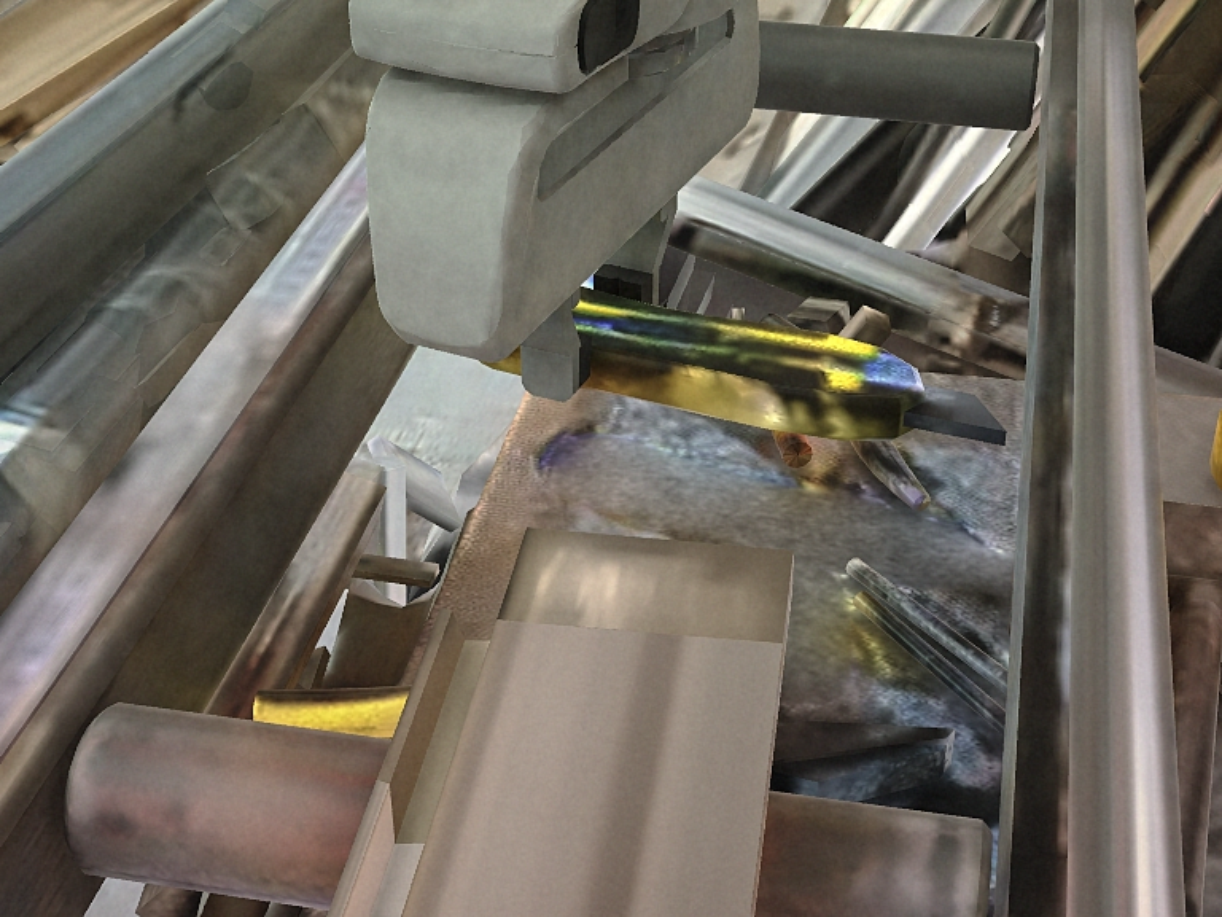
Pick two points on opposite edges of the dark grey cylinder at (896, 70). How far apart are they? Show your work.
True size: about 3.5 cm
Edges: (892, 120), (900, 30)
Size in the image = sqrt((900 - 892)^2 + (120 - 30)^2) = 90 px
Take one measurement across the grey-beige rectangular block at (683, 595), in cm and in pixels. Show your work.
True size: about 5.9 cm
Edges: (518, 553), (789, 622)
Size in the image = sqrt((789 - 518)^2 + (622 - 553)^2) = 280 px
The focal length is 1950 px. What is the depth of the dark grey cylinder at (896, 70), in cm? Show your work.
Distance = focal length * true size / size in the image = 1950 * 3.5 / 90 = 75.8 cm
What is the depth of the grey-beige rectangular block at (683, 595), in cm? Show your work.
Distance = focal length * true size / size in the image = 1950 * 5.9 / 280 = 41.1 cm
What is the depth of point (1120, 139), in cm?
60.1
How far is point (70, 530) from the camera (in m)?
0.478
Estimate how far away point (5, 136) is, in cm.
228.8
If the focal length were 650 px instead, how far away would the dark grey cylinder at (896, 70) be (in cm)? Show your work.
Distance = focal length * true size / size in the image = 650 * 3.5 / 90 = 25.3 cm
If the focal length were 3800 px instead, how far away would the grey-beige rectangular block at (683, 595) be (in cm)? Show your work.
Distance = focal length * true size / size in the image = 3800 * 5.9 / 280 = 80.1 cm
